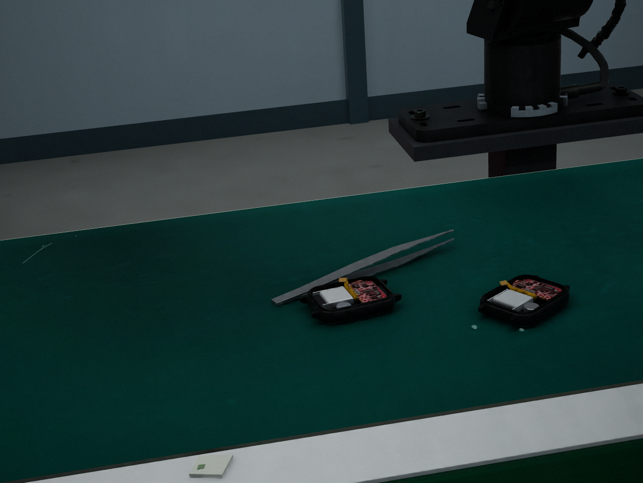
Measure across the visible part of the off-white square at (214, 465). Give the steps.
Actual size ≈ 1.6 cm
Opposite edges: (193, 465), (228, 465)
Size in the image = 228 − 193 = 35 px
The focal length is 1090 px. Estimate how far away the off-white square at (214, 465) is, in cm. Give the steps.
Depth = focal length × actual size ÷ size in the image = 1090 × 1.6 ÷ 35 = 49.8 cm
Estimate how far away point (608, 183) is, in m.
0.801
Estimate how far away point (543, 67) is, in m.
0.871
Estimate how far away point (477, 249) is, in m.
0.707
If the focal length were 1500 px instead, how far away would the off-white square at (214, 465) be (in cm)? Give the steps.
Depth = focal length × actual size ÷ size in the image = 1500 × 1.6 ÷ 35 = 68.6 cm
